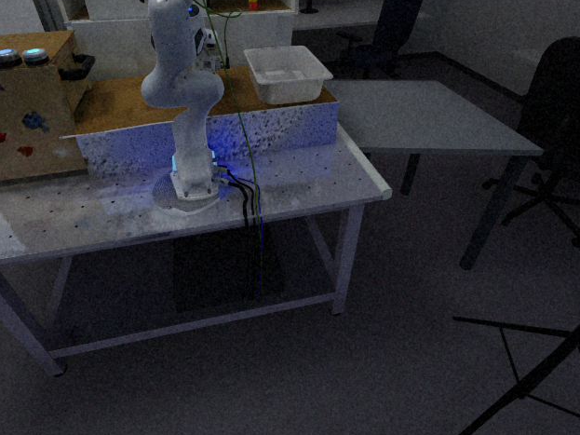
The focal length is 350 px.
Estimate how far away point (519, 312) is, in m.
1.723
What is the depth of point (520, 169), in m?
1.513
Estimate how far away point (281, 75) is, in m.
1.602
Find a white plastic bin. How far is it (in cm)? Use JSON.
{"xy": [277, 65], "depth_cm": 165.8}
